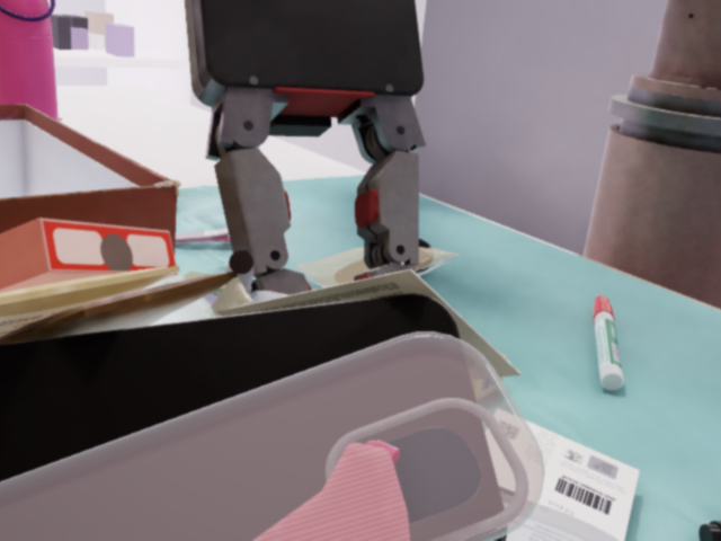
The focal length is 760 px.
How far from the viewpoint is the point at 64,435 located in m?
0.192

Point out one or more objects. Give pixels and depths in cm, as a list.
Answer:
- green white marker (614,373): 46.5 cm

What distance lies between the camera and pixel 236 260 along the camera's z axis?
23.8 centimetres

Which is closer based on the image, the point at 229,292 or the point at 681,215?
the point at 229,292

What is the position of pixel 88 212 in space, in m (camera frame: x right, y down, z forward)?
(-0.147, -0.031, 0.409)

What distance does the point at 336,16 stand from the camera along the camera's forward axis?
473mm

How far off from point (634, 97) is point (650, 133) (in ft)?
0.142

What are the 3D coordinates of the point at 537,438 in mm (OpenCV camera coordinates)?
(87, 83, 372)

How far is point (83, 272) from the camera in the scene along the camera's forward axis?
237 mm

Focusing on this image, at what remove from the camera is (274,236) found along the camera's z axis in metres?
0.438

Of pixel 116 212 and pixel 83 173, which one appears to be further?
pixel 83 173

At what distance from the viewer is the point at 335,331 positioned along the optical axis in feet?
0.646

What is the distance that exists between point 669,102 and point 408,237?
0.362 metres

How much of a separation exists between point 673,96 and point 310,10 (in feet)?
1.279

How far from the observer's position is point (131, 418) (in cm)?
19.2

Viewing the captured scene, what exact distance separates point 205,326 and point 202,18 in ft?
0.944

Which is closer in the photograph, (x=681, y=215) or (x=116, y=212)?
(x=116, y=212)

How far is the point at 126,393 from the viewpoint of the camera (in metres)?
0.196
